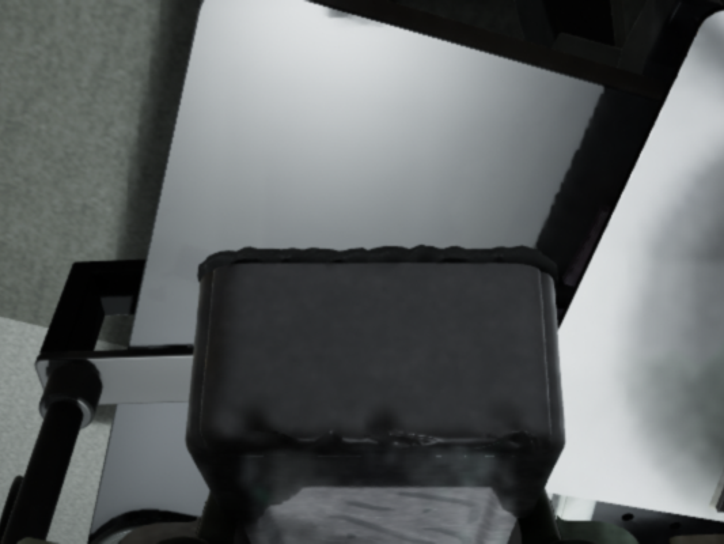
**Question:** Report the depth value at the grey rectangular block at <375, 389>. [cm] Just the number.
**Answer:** 12.9

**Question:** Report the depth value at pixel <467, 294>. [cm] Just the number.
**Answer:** 13.5

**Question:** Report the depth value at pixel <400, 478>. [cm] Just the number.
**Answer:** 14.3

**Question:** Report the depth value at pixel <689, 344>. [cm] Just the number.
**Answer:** 34.7

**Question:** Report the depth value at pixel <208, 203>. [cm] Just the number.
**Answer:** 37.9

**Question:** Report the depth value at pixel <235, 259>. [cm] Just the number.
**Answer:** 13.8

